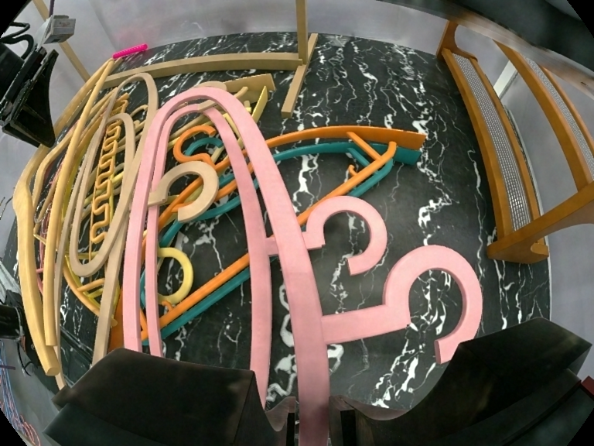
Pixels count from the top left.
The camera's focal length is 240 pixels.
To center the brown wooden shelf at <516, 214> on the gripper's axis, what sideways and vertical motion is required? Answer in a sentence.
Move the gripper 0.276 m right and 0.078 m up.

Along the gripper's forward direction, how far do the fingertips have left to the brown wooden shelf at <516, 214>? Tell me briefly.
Roughly 0.132 m.

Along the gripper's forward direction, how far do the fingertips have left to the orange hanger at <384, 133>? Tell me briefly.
Roughly 0.172 m.

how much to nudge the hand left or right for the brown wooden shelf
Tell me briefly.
Just about 0.276 m right.

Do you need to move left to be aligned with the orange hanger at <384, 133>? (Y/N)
N.

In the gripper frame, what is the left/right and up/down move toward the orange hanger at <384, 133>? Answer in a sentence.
The alignment correction needed for the orange hanger at <384, 133> in gripper coordinates is 0.090 m right and 0.161 m up.

